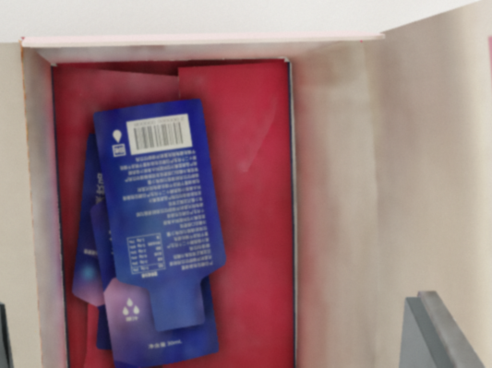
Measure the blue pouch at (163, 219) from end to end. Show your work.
Real size ~ 13.4 cm
Opposite edges: (146, 104), (180, 327)
Size in the image = sqrt((180 - 146)**2 + (327 - 104)**2) = 226 px
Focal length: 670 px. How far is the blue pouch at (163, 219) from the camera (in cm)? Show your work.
Distance from the camera = focal length * real size / size in the image = 670 * 13.4 / 226 = 39.7 cm
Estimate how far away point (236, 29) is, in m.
0.431
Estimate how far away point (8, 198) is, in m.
0.287
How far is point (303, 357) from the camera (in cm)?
44.2
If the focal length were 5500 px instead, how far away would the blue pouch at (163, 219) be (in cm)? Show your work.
Distance from the camera = focal length * real size / size in the image = 5500 * 13.4 / 226 = 326.1 cm
